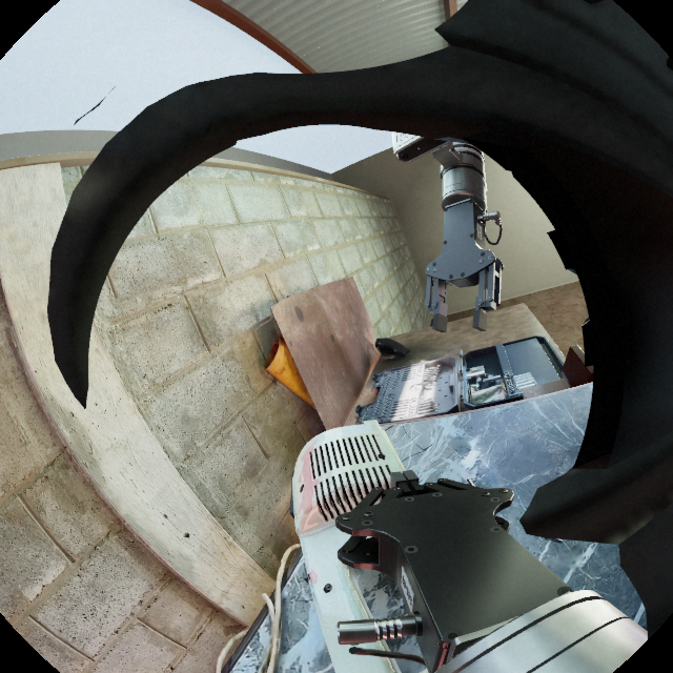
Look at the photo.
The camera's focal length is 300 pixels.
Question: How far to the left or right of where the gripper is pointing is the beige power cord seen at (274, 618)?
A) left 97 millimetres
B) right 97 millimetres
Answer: A

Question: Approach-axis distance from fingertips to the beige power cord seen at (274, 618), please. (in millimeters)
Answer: 6 millimetres

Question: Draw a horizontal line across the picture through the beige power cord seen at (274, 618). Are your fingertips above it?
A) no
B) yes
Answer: B

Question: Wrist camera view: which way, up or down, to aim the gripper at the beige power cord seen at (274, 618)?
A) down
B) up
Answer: A

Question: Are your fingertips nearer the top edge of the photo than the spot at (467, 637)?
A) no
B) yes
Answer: B

